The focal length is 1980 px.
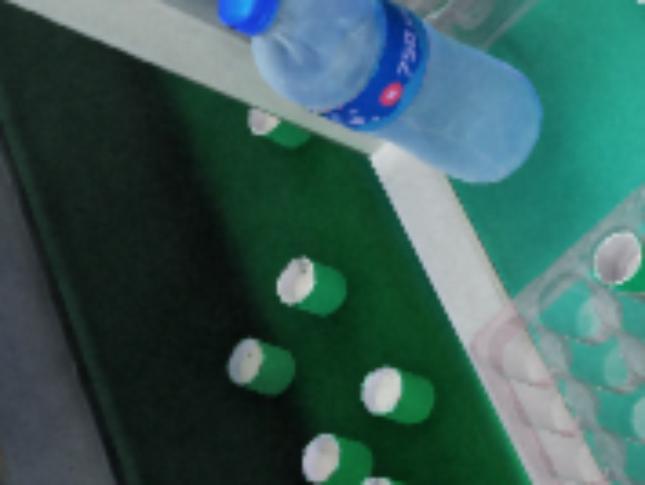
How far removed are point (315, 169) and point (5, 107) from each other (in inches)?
14.04

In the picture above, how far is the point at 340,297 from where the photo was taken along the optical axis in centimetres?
126.6

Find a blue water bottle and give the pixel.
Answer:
(358, 56)

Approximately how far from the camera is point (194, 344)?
135.8cm

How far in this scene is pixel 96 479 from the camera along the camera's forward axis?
1.369m

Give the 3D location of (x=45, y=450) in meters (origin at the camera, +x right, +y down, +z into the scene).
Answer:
(-0.197, 0.148, 1.413)

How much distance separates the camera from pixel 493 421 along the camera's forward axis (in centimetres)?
116.9

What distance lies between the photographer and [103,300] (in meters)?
1.434

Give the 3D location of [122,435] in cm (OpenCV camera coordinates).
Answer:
(-14.0, 13.5, 138.3)

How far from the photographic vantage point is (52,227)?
4.907 ft

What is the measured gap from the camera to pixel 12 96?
5.163 ft

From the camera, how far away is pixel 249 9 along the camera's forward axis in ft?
3.387
